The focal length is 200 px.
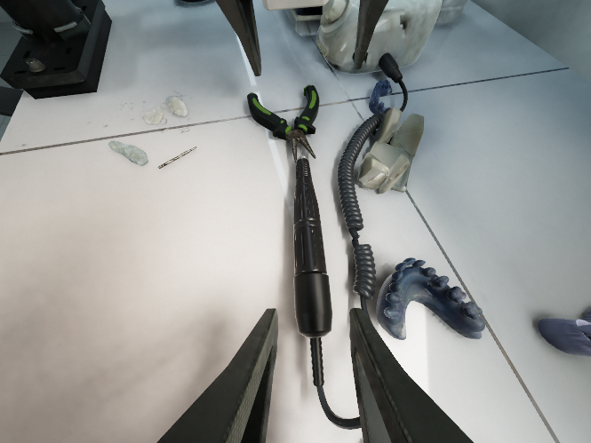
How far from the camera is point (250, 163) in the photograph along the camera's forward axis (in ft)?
0.661

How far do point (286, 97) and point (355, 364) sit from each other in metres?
0.274

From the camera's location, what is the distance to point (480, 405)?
123 millimetres

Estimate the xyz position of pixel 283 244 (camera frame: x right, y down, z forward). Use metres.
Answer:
(-0.009, 0.019, 0.166)

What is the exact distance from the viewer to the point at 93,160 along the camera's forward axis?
19.9cm

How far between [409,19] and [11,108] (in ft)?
2.242

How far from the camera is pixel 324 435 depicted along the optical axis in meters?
0.116

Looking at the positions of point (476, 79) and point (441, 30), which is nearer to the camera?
point (476, 79)

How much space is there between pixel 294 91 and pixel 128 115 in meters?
0.193

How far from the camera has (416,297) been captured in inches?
5.52

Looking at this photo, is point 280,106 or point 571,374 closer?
point 571,374

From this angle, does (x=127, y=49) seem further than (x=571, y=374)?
Yes

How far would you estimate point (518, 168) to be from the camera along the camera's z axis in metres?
0.207

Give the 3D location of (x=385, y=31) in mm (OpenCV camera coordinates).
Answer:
(108, -227, 233)

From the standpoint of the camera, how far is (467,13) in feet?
1.210

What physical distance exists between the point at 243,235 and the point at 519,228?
9.81 inches

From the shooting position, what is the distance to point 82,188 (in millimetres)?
185
